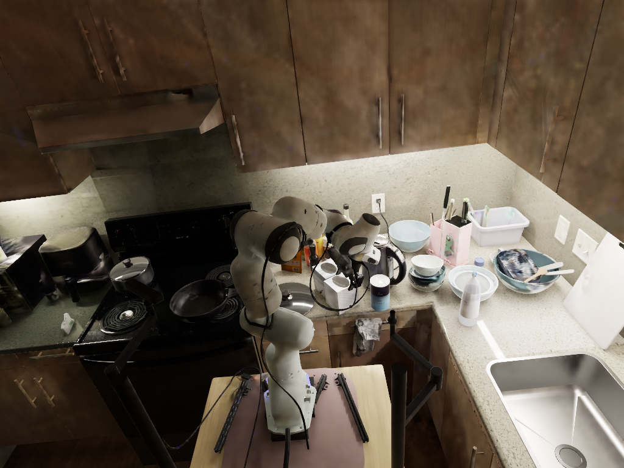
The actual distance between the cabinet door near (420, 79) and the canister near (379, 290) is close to 0.9 m.
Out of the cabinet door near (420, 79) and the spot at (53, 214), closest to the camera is the cabinet door near (420, 79).
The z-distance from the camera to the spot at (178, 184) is 2.0 m.
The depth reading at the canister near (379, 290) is 1.6 m.
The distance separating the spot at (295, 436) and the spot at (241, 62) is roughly 1.3 m.
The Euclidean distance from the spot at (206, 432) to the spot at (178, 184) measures 1.2 m.
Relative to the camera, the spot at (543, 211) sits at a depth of 1.8 m.
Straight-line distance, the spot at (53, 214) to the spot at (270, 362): 1.6 m.
